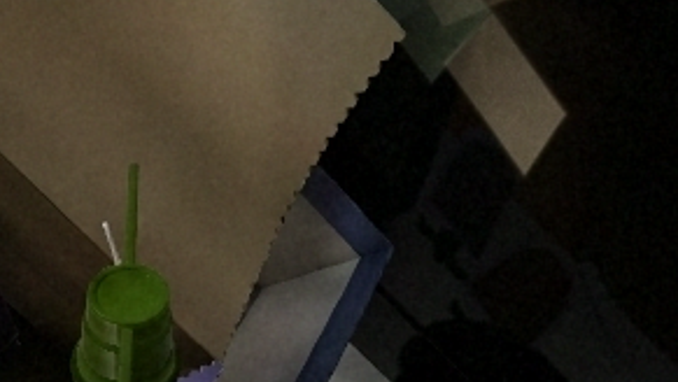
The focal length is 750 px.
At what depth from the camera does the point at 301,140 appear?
0.660 ft

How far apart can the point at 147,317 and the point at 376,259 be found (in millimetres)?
272

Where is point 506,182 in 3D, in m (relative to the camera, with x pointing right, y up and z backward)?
(0.069, 0.004, -0.344)

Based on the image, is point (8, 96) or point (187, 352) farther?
point (187, 352)

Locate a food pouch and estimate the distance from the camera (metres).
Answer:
[138,376], 0.114 metres

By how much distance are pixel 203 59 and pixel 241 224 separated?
0.188 ft

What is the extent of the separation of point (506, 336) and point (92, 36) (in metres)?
0.288

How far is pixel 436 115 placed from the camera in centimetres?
33.2

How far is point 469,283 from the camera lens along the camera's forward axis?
0.395 metres

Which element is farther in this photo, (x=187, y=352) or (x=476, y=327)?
(x=476, y=327)

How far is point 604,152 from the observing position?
0.318 metres

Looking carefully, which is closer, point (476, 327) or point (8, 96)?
point (8, 96)

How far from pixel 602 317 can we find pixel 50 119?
0.273 m

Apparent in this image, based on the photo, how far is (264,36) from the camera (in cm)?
18.4

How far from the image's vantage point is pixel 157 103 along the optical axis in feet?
0.679

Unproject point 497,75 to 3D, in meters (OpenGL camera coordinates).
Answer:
(0.059, 0.045, -0.310)

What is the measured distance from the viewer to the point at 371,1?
170 millimetres

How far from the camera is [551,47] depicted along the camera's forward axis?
11.61 inches
